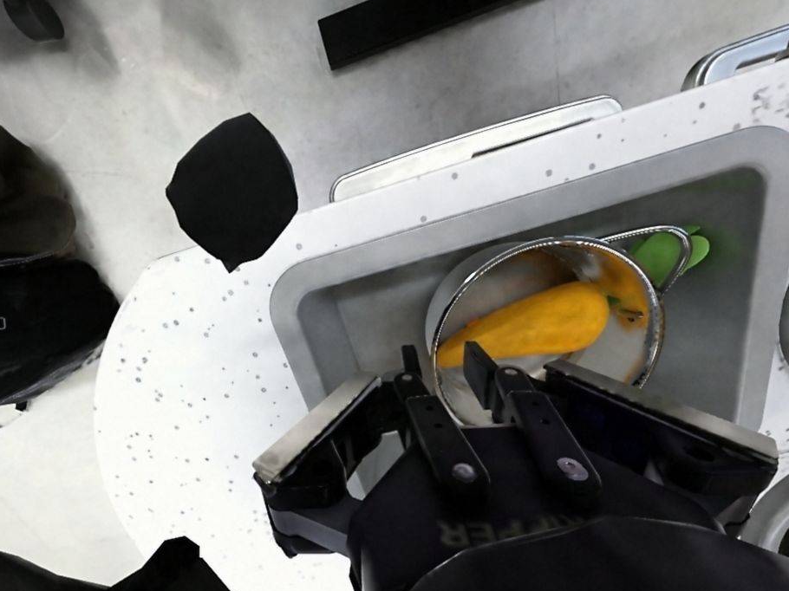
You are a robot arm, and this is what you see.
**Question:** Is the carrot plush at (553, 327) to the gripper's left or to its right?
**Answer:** Right.

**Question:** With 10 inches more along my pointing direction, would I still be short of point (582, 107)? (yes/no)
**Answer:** No.

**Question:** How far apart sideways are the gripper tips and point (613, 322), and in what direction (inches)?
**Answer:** Right: 4.6 inches.

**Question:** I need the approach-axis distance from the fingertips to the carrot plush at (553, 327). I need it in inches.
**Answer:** About 0.7 inches.

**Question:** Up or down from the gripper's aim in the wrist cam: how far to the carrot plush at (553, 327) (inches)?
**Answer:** Up: 0.5 inches.

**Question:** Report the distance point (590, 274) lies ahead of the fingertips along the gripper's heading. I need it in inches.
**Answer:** About 1.6 inches.

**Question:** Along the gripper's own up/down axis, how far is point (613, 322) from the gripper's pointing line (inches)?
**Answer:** Up: 0.5 inches.

